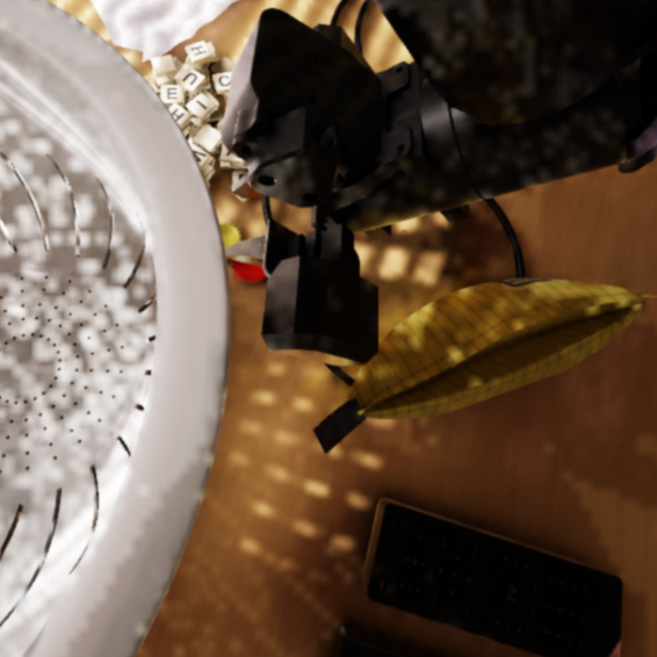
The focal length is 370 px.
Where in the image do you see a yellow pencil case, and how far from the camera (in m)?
(529, 313), 0.256 m

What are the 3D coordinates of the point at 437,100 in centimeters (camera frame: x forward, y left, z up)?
(13.0, -4.0, 8.9)

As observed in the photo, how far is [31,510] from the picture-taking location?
0.660ft

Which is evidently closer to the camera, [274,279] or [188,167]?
[188,167]

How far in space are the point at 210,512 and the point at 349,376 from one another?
12.9cm

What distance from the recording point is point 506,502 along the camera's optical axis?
30.0 cm

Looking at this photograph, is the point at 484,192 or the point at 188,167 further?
the point at 484,192

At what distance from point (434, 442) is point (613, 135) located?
0.747ft

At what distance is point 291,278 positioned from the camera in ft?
0.504

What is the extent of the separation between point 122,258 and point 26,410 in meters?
0.104

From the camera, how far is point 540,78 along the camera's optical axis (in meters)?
0.084

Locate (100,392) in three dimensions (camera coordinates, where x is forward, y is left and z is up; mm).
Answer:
(220, 142, -35)

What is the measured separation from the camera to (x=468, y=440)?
30.0 centimetres

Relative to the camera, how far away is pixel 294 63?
117mm

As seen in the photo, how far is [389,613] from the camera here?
0.909 ft

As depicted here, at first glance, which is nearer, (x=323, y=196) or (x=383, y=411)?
(x=323, y=196)

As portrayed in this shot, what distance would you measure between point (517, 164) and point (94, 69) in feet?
0.484

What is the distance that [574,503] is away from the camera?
31.0 centimetres
